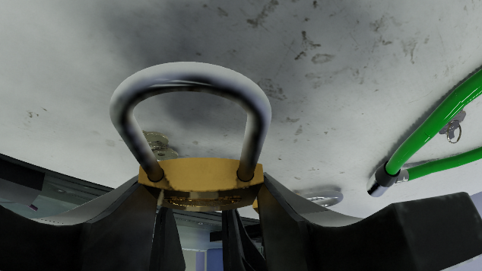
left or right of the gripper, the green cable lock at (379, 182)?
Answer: Right
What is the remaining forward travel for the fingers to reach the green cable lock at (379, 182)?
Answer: 3.6 centimetres
